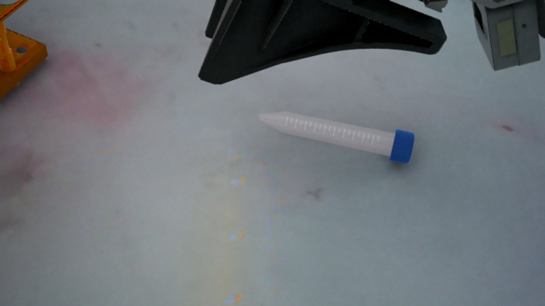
The real-world distance between point (294, 14) and point (305, 7) is approximately 0.3 inches.
Comparing how far point (22, 77) and point (278, 5) are from the camera, the farther is point (22, 77).
The distance from the camera to point (294, 14) comes out to 13.0 inches.
Point (210, 78) and point (22, 77) are 6.9 inches apart.
From point (265, 34) to point (246, 52) it is 0.6 inches.
